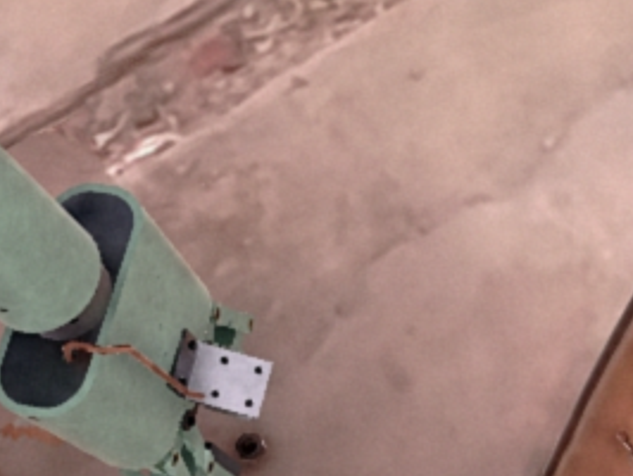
What is the distance between the camera and the surface at (182, 284), in centimeters? Just the number. 54.1
In this picture, how far from the camera is the surface at (27, 348), in centimeters? Just the number. 48.7
Need depth of the surface at (193, 312) from the camera. Answer in centimeters. Just the number. 55.7
Say whether the surface at (617, 412) sits closer to the lens than the surface at (3, 393) does. No
The surface at (167, 420) — depth, in centimeters? Just the number. 54.4
the surface at (615, 415) further than 100cm from cam No
distance from the surface at (167, 420) to the surface at (27, 348), in centimeters? Just the number. 8.3
Distance between the surface at (3, 393) and the surface at (193, 312) please
Answer in centimeters. Just the number. 10.4
